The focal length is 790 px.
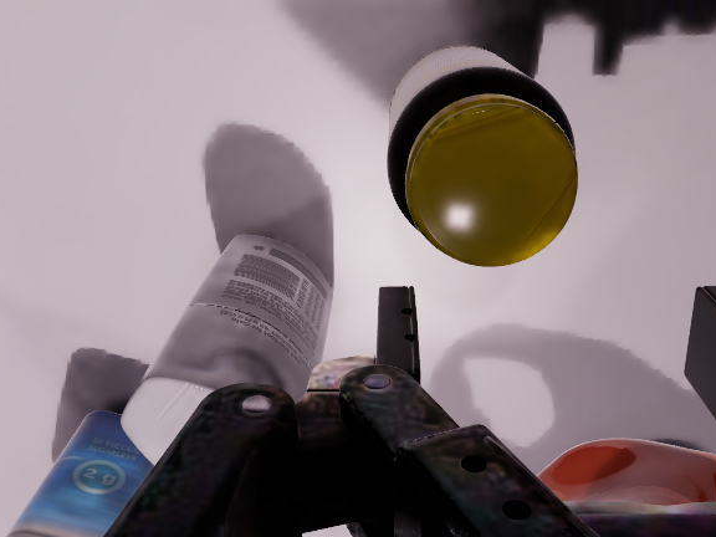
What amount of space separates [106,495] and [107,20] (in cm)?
16.7

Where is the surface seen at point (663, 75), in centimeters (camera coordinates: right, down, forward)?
(10.7, -6.8, 27.6)

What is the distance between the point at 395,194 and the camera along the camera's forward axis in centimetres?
20.9

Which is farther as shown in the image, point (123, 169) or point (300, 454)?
point (123, 169)

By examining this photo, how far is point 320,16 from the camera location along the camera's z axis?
274mm

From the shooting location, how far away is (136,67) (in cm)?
28.3

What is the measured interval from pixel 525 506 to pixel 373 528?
40 millimetres

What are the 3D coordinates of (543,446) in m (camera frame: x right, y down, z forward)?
(0.077, 0.074, 0.328)

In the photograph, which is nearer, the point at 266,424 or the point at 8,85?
the point at 266,424

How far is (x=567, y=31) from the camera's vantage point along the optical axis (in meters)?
0.272

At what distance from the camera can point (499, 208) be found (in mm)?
181

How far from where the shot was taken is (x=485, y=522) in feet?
0.275

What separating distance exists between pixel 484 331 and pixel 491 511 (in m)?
0.229

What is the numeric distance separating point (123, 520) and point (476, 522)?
0.041m

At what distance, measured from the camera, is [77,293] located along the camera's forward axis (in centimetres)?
31.4

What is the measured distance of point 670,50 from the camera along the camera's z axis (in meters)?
0.273

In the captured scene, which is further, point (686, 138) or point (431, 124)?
point (686, 138)

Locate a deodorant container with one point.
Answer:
[291,296]
